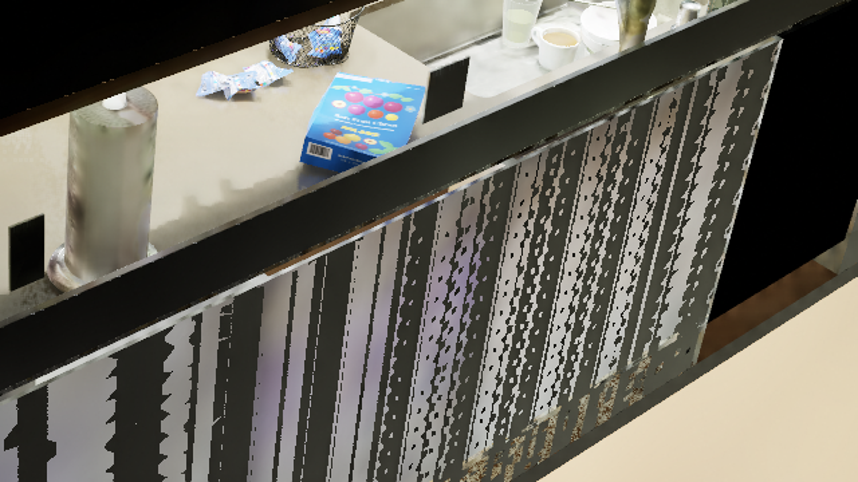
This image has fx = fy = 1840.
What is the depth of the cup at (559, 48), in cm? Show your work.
Actual size: about 8.3 cm
Edge pixels: (538, 48), (577, 48)
Size in the image = 577 - 538 = 39 px
Depth = focal length * actual size / size in the image = 1840 * 8.3 / 39 = 391.6 cm
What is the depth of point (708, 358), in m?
4.453
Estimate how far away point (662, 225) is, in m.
3.943
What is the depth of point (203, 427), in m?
3.073
